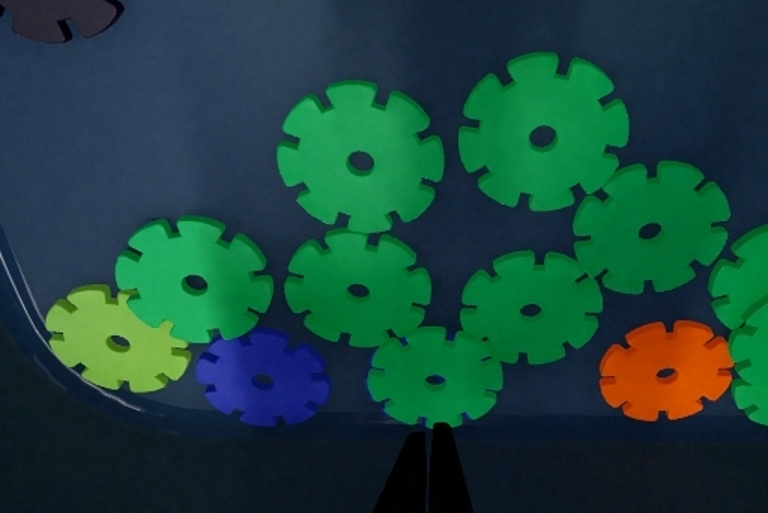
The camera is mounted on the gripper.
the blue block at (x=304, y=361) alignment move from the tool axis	left by 0.032 meters, up by 0.004 meters
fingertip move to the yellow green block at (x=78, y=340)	left by 0.084 meters, up by 0.011 meters, forward by 0.020 meters
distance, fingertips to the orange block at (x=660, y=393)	0.061 meters
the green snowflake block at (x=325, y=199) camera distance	0.119 meters
